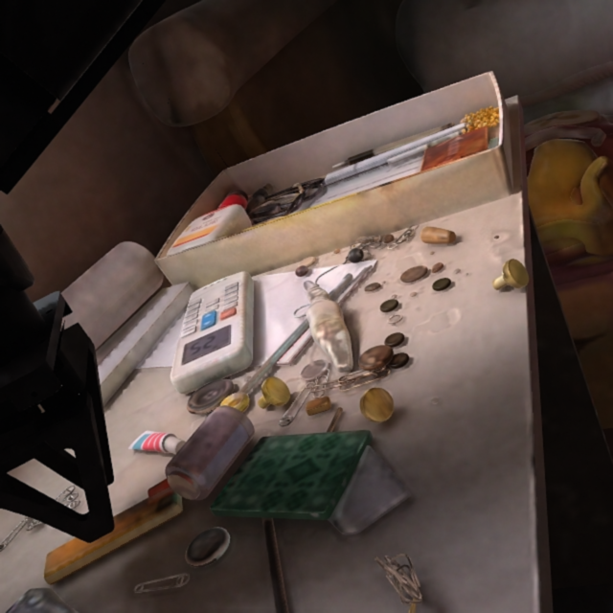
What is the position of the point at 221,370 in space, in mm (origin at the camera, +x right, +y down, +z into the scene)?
(-55, 42, 478)

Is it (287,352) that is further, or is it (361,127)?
(361,127)

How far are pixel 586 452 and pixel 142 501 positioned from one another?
70.0 centimetres

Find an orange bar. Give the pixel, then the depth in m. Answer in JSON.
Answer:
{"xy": [162, 505], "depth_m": 0.373}

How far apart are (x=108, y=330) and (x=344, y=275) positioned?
22.3 centimetres

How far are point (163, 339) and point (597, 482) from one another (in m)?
0.639

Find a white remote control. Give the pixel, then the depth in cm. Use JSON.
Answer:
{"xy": [212, 346], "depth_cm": 49.1}

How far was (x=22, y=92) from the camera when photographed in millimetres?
287

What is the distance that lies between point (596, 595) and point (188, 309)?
79.0 cm

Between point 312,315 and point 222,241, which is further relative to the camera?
point 222,241

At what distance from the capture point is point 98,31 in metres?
0.276

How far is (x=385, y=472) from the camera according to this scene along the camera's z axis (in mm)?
329

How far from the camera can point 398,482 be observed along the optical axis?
320 mm

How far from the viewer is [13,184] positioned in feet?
0.987

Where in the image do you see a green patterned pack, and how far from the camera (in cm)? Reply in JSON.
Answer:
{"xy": [307, 465], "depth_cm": 35.1}

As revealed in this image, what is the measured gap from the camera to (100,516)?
0.351 metres

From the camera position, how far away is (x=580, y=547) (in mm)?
1009

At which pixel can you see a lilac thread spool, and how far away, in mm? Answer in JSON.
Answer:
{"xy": [218, 442], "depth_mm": 379}

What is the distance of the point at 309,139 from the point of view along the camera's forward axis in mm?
772

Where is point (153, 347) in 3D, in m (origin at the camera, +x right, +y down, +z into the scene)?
(-0.122, 0.032, 0.582)

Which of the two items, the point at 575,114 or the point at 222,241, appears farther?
the point at 575,114

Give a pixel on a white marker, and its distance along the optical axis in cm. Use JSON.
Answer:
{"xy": [327, 181], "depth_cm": 74.4}
